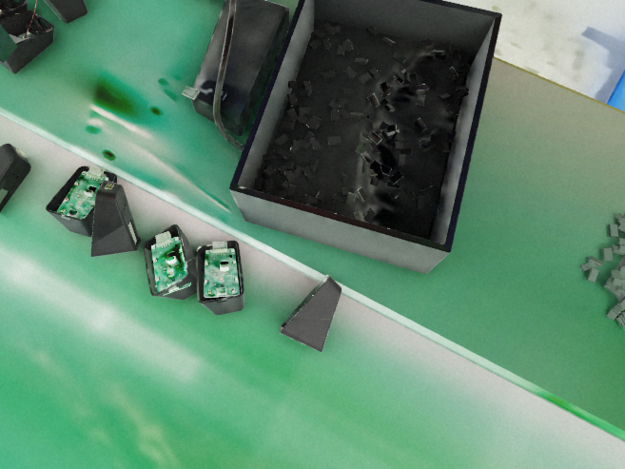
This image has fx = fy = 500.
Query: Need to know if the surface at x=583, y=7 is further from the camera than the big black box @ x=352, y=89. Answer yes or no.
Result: Yes
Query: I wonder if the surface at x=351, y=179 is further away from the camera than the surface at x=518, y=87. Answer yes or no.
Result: No
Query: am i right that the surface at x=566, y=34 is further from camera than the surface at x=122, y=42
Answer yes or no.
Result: Yes
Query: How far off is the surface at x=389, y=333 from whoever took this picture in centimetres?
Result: 46.3 cm.
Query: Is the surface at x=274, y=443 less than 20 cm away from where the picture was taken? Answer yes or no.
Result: No
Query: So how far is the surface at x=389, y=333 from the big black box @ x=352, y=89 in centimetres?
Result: Somewhere around 22.9 cm.
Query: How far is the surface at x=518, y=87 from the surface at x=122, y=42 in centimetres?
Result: Estimated: 42.4 cm.
